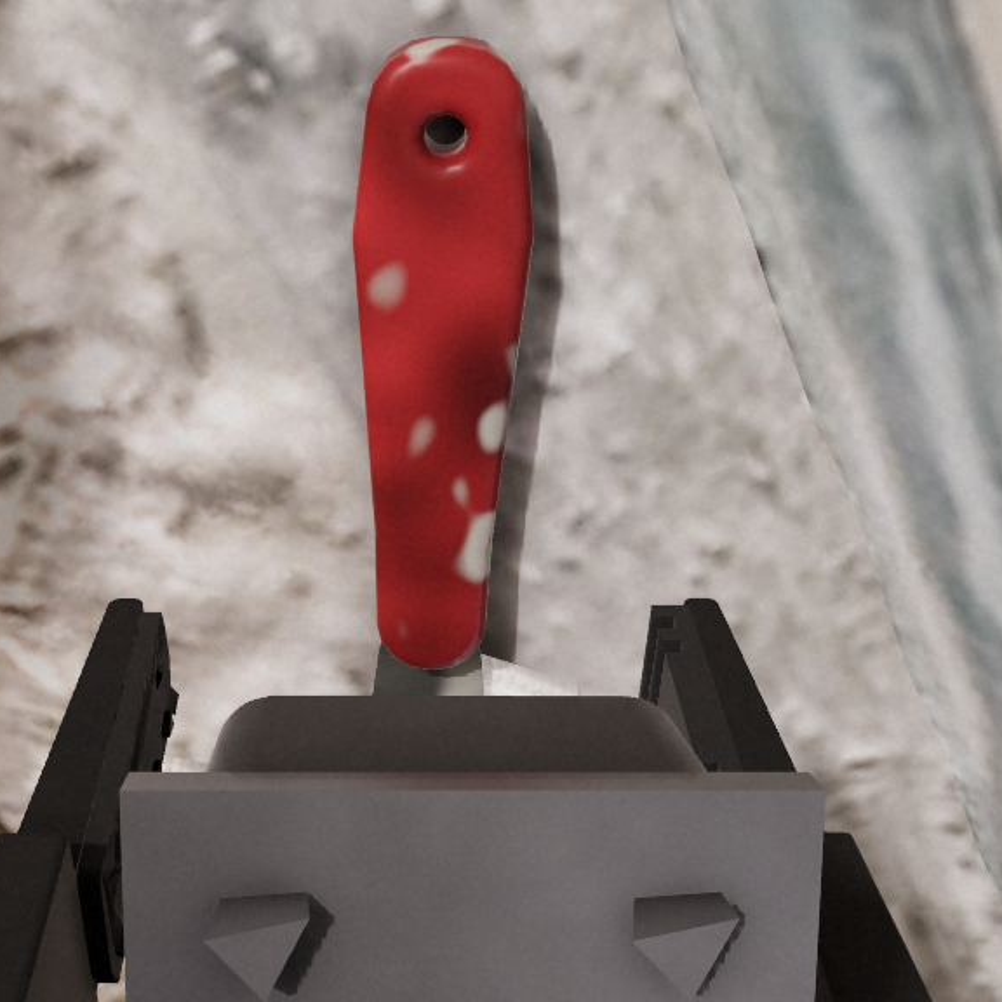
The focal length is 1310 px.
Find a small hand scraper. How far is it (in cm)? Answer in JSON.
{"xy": [425, 218], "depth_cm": 18.3}
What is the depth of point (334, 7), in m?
0.178
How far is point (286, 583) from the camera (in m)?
0.232
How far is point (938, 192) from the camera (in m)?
0.177
